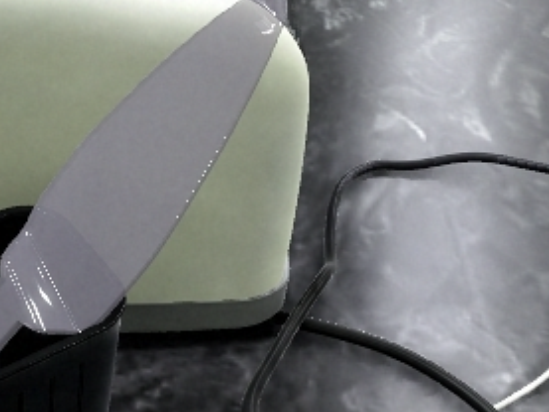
Operator: What's the camera depth reading for the point at (161,260) (centimeters)?
Robot: 39.1 centimeters
Operator: Is the grey utensil at (195,88) further away from the camera than the point at (6,44)? Write 1 for yes and 0 for no.
Robot: 0
Operator: Camera distance of the point at (534,8) (centimeters)?
Robot: 76.1 centimeters
